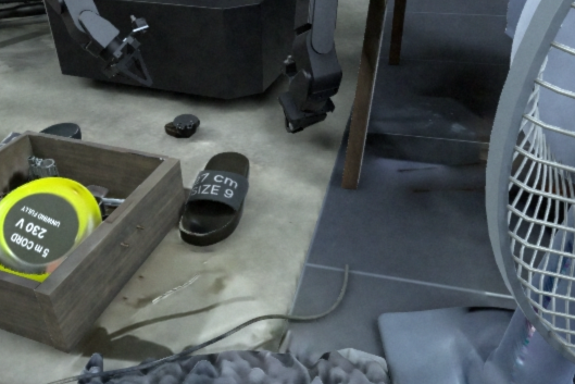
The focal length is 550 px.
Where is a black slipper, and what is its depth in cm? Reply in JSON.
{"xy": [208, 225], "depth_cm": 91.4}
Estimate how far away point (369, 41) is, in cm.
90.9
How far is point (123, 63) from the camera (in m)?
1.157
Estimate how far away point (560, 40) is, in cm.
33.5
